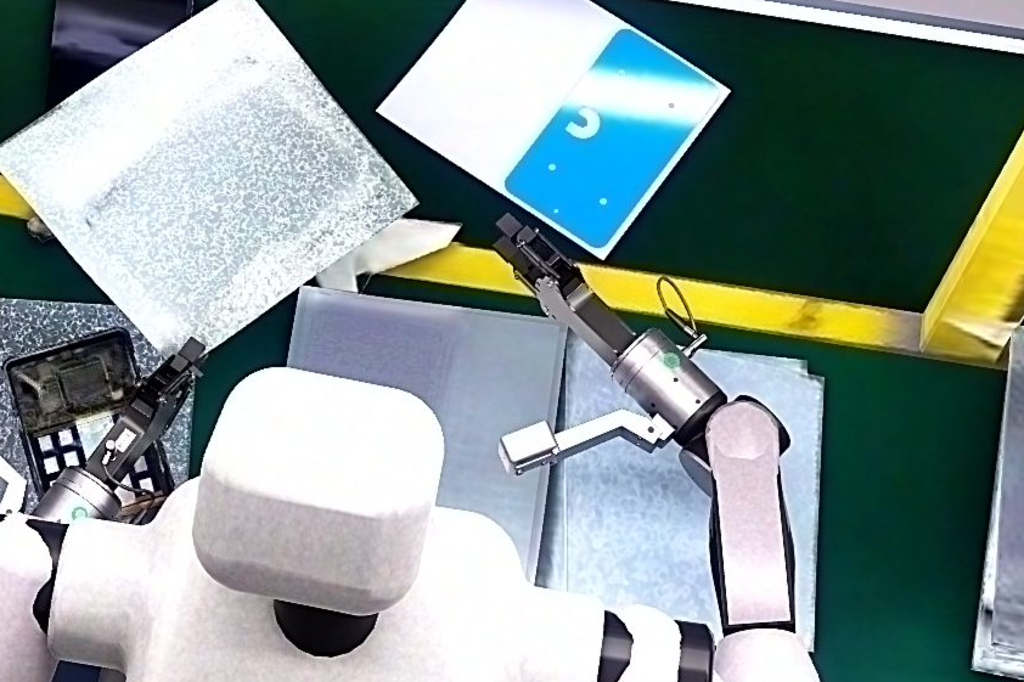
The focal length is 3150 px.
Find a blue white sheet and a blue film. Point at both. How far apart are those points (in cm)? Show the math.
Blue white sheet: pixel (487, 110), depth ≈ 285.9 cm
Blue film: pixel (615, 173), depth ≈ 283.6 cm
Difference across the image ≈ 12.8 cm
Depth difference = 285.9 - 283.6 = 2.3 cm
Straight-line distance = √(difference across the image² + depth difference²) = √(12.8² + 2.3²) = 13.0 cm
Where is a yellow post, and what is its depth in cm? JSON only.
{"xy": [994, 263], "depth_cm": 256.6}
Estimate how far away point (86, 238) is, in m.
2.66
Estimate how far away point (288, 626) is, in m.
2.12
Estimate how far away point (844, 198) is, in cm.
284.0
